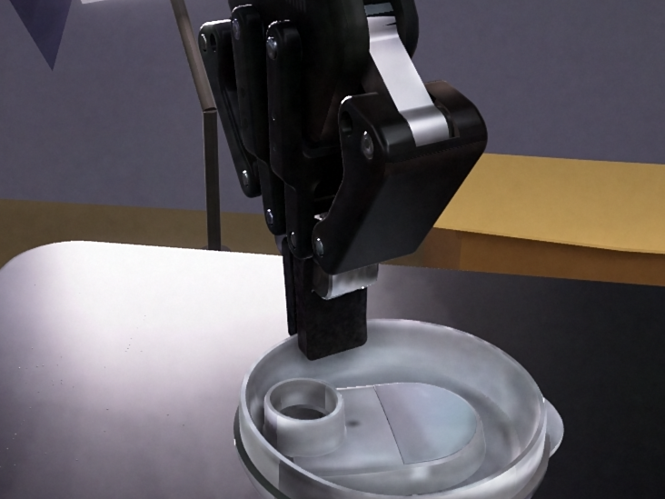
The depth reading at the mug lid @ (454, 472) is 240 millimetres.
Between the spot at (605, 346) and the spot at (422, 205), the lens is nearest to the spot at (422, 205).
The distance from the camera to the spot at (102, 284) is 678 millimetres.
